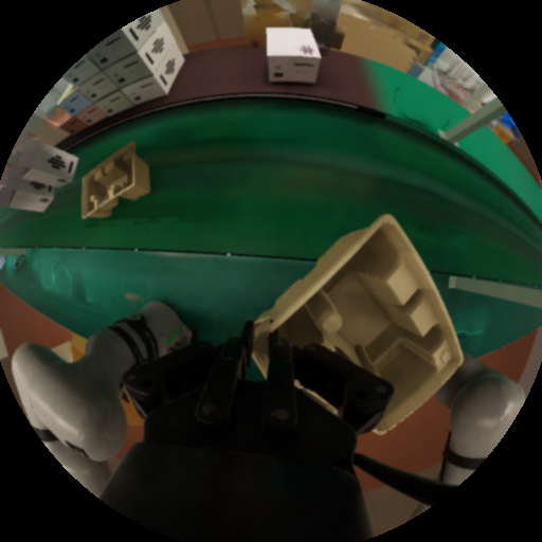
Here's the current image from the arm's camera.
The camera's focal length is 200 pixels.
Q: Estimate how far from the lens the tan tray at (x=95, y=202) is. Give it in centimeters. No need to be exact.
A: 36
Q: Tell me which of the spot at pixel (x=321, y=413) and the closed white box at (x=149, y=86) is more distant from the lens.
A: closed white box at (x=149, y=86)
Q: Figure out whether the spot at pixel (x=281, y=479) or the spot at pixel (x=382, y=422) is nearer the camera.
A: spot at pixel (x=281, y=479)
Q: i need the depth for the spot at pixel (x=310, y=82)
Give it in centimeters. No need to be exact.
A: 39
Q: In this picture, how far from the camera is the spot at pixel (x=299, y=439)? Give it in centimeters. No need to be exact.
A: 5
